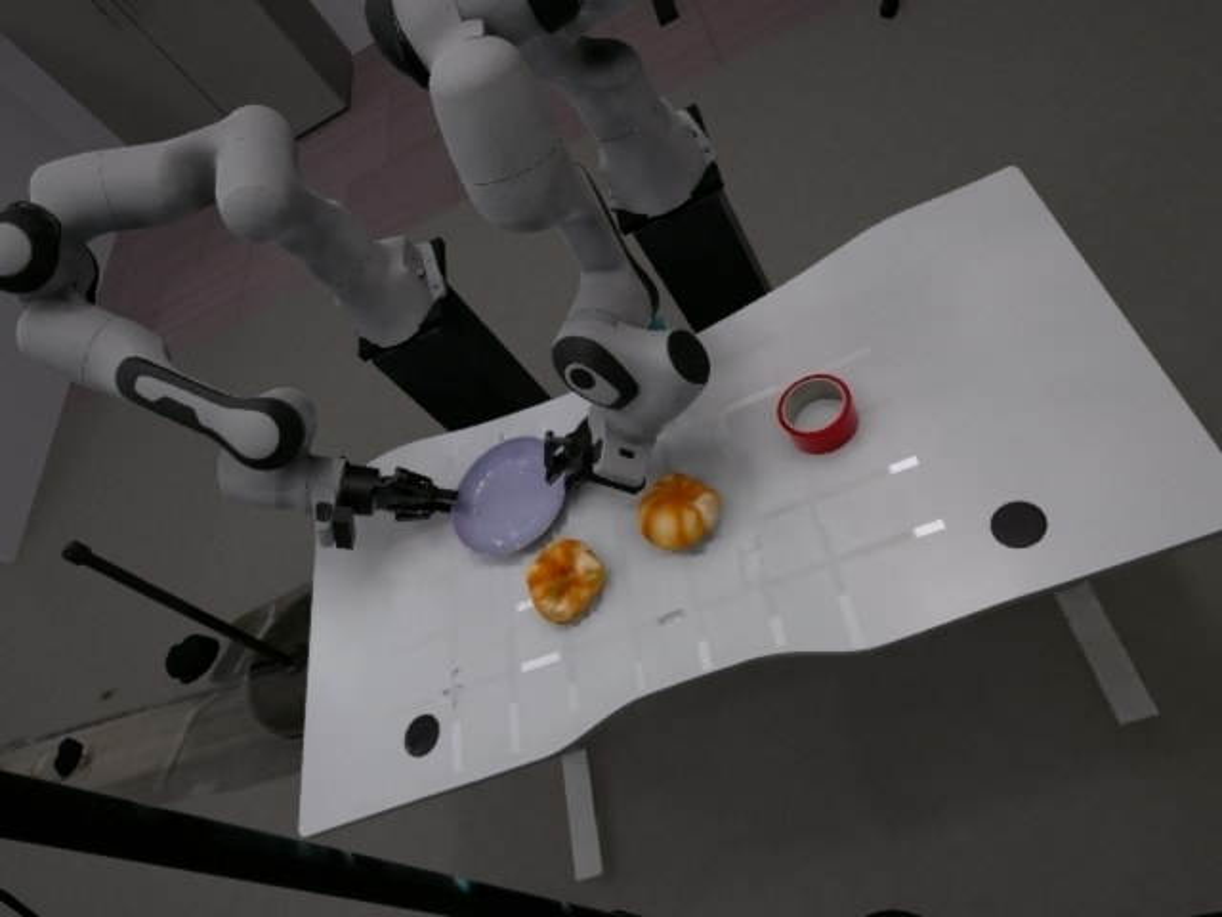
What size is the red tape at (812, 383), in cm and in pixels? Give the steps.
Actual size ≈ 10.6 cm
Edges: (800, 378), (836, 450)
Size in pixels = √((836 - 800)² + (450 - 378)²) = 80 px
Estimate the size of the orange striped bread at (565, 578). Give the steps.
Actual size ≈ 10.5 cm
Edges: (536, 608), (592, 552)
Size in pixels = √((592 - 536)² + (608 - 552)²) = 79 px
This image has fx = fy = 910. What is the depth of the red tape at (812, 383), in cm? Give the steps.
Distance from the camera = focal length × actual size / size in pixels = 910 × 10.6 / 80 = 120.6 cm
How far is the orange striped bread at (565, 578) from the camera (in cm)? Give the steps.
Distance from the camera = focal length × actual size / size in pixels = 910 × 10.5 / 79 = 120.9 cm
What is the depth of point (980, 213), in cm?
124.4
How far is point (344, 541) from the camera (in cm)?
133.4
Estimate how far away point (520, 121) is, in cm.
84.2
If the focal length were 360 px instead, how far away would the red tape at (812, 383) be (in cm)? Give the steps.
Distance from the camera = focal length × actual size / size in pixels = 360 × 10.6 / 80 = 47.7 cm
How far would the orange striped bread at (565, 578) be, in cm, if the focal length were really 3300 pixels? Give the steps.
Distance from the camera = focal length × actual size / size in pixels = 3300 × 10.5 / 79 = 438.6 cm
